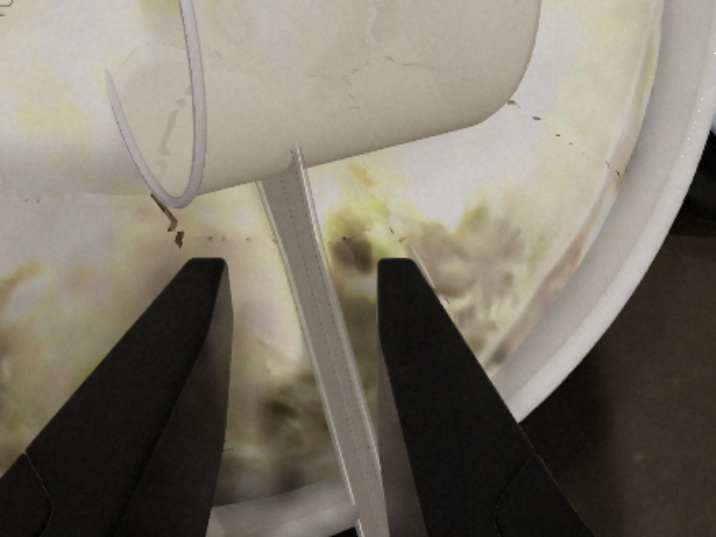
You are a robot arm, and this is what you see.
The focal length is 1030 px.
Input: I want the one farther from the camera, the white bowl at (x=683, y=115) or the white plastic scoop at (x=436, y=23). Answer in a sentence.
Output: Checking the white bowl at (x=683, y=115) against the white plastic scoop at (x=436, y=23), the farther from the camera turns out to be the white bowl.
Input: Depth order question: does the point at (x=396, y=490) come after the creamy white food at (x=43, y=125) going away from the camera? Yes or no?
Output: no
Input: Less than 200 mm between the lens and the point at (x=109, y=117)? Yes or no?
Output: yes
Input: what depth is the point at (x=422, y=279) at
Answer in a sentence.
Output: The point at (x=422, y=279) lies at roughly 110 mm from the camera.
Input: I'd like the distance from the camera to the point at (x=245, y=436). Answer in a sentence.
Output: The camera sees the point at (x=245, y=436) at a depth of 133 mm.
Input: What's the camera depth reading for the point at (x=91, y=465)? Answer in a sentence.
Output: From the lens, the point at (x=91, y=465) is about 86 mm away.
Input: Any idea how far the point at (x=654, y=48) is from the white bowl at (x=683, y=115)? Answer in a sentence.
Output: The distance from the point at (x=654, y=48) to the white bowl at (x=683, y=115) is 14 mm.
